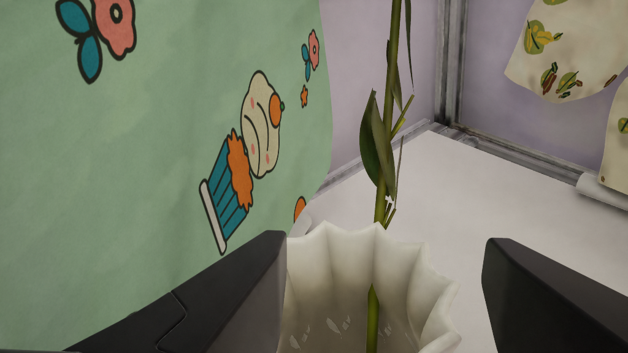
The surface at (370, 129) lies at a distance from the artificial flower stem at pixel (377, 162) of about 12 mm.
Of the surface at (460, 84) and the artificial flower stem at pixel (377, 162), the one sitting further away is the surface at (460, 84).
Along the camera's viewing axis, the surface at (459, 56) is 727 mm out.
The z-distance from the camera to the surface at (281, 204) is 391 mm.
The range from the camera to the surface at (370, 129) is 184 mm.
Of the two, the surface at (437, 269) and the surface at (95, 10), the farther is the surface at (437, 269).
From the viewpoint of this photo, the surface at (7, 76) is 160 mm away.
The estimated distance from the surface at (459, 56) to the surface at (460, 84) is 40 mm.
